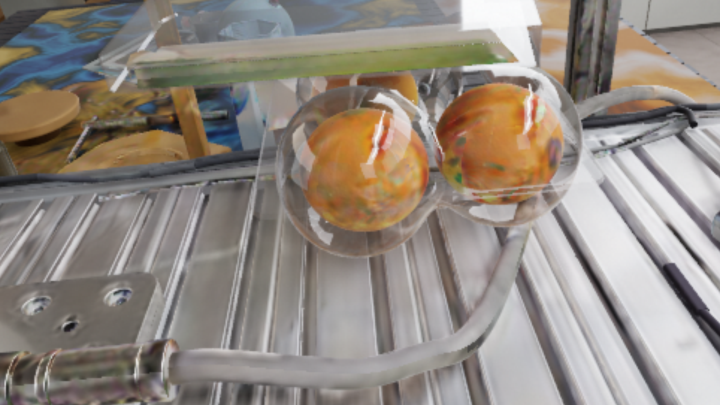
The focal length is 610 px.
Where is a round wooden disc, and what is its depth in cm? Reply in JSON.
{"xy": [5, 123], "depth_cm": 73.5}
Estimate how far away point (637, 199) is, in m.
0.397
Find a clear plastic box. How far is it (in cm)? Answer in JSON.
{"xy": [311, 26], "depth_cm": 34.6}
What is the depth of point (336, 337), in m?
0.316
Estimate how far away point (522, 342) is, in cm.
30.3
